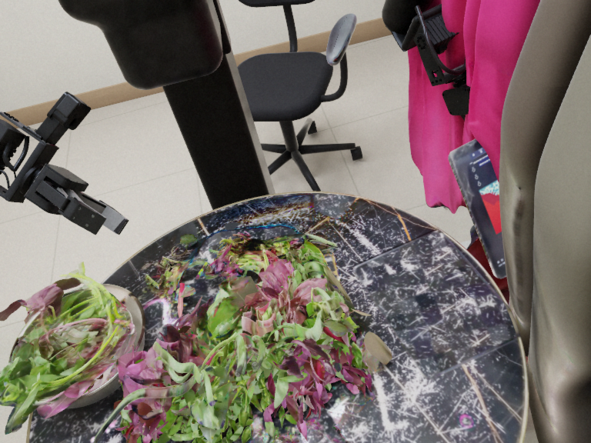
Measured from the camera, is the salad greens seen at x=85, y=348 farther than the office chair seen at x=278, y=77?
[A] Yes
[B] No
B
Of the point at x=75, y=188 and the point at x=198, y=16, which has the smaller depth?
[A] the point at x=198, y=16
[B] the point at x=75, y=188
B
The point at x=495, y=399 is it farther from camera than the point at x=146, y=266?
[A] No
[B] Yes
A
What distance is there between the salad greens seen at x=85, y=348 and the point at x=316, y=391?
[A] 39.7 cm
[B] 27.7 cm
A
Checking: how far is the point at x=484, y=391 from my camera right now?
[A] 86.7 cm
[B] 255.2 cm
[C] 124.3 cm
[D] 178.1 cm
A
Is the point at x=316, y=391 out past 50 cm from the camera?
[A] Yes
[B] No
A
